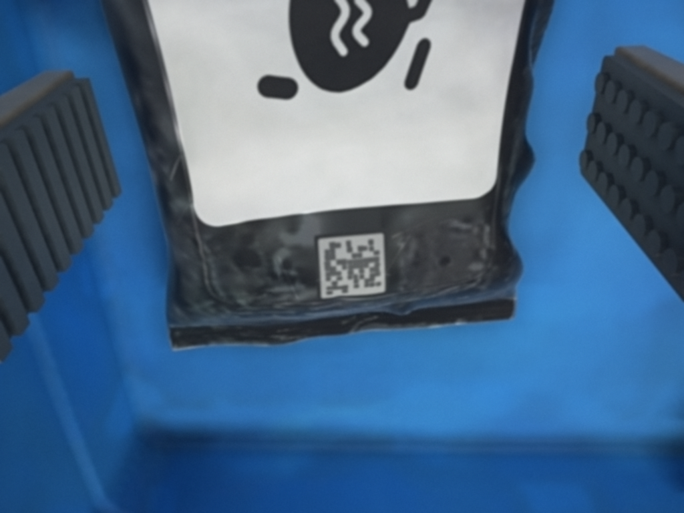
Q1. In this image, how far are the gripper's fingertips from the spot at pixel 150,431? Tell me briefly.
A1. Around 13.8 cm, I'd say.

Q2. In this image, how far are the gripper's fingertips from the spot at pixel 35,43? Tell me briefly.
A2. Around 6.8 cm, I'd say.

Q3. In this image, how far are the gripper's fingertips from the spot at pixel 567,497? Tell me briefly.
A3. Around 15.1 cm, I'd say.

